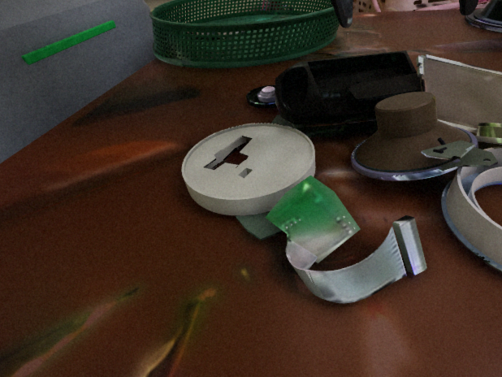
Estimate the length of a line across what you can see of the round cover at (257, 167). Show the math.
True size ~ 7.7 cm
Endpoints: (185, 182), (315, 156)
Apparent size = sqrt((315 - 185)**2 + (182 - 156)**2) = 133 px
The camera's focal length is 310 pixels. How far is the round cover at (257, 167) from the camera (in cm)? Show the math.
Distance = focal length * true size / apparent size = 310 * 7.7 / 133 = 17.9 cm
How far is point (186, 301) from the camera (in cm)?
13.1
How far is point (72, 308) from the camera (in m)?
0.132
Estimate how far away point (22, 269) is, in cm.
14.9
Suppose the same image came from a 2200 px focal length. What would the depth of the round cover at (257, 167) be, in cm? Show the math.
Distance = focal length * true size / apparent size = 2200 * 7.7 / 133 = 127.4 cm
